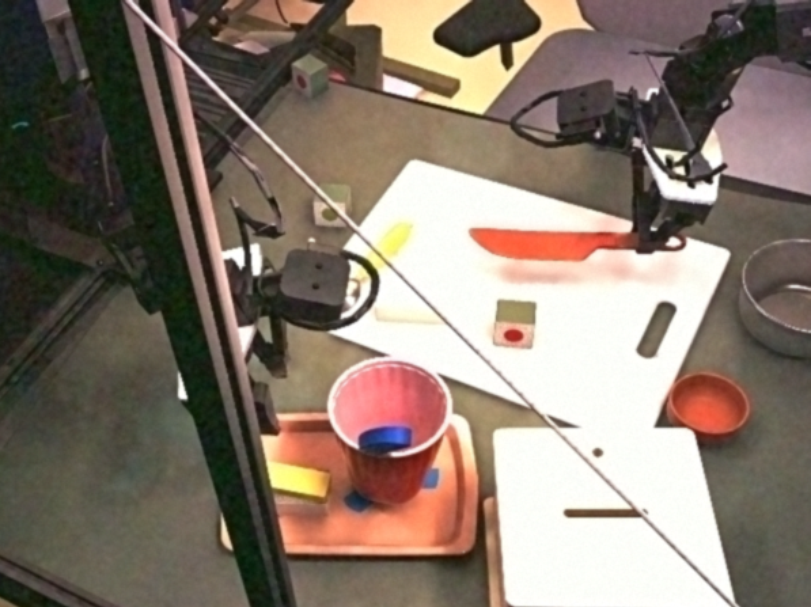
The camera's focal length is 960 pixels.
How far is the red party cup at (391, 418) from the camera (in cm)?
82.9
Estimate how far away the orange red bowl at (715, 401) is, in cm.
79.6
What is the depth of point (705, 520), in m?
0.68
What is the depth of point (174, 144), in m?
0.31
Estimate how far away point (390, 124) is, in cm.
116.9
